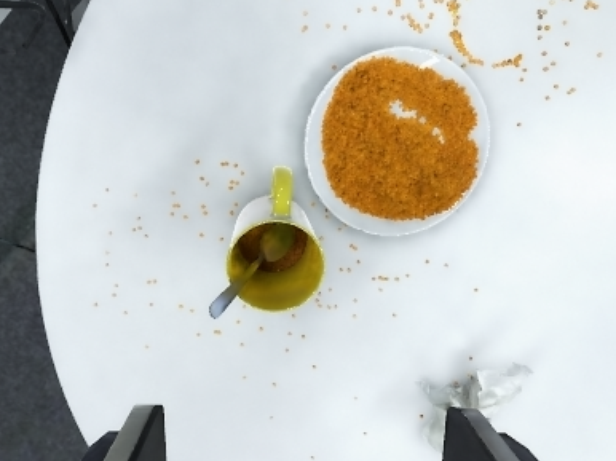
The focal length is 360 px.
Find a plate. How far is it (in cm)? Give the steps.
Position in the image: (426, 58)
Endpoints: (328, 209), (465, 72)
Apparent size = √((465 − 328)² + (209 − 72)²) = 194 px
True size ≈ 19.0 cm
Distance = focal length × true size / apparent size = 360 × 19.0 / 194 = 35.3 cm
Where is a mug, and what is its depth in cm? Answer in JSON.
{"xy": [305, 271], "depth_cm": 34.7}
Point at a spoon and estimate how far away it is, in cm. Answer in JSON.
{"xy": [272, 240], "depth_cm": 36.8}
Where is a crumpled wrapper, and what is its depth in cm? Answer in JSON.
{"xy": [493, 394], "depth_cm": 42.3}
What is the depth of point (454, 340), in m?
0.435
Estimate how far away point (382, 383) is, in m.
0.443
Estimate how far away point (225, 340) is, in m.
0.421
